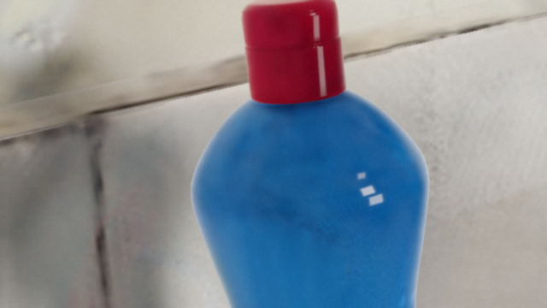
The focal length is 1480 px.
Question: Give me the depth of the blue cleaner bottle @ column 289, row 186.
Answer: 39.8 cm

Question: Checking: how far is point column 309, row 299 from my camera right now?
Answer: 40.8 cm

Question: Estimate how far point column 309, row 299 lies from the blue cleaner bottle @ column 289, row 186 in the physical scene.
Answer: 3.3 cm

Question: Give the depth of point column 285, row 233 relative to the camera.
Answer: 40.0 cm

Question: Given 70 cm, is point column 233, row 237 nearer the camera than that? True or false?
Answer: True

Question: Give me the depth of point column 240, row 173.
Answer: 40.5 cm

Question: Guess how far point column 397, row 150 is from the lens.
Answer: 41.2 cm

